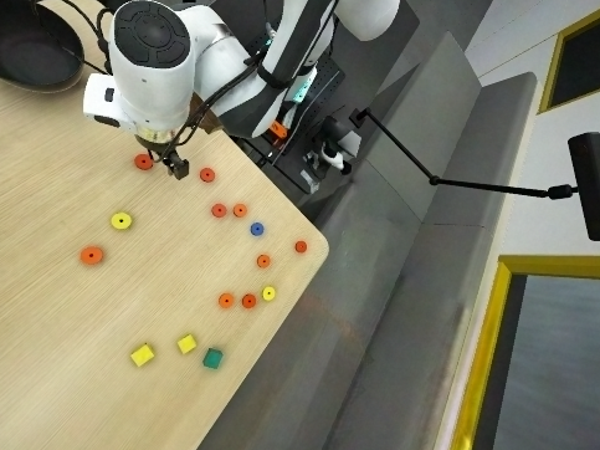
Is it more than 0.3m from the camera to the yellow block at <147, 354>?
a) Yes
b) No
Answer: a
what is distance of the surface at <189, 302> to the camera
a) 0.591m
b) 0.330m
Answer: a
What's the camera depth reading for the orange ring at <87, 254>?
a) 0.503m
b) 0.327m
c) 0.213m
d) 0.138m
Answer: a
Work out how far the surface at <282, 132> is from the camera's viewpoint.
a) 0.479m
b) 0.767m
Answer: b
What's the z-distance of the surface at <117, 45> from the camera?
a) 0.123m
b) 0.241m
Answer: b
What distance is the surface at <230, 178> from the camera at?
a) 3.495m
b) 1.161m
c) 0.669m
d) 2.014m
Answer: c
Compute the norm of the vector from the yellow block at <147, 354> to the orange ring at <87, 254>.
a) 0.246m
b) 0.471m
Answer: a
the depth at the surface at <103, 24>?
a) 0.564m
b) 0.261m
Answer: a
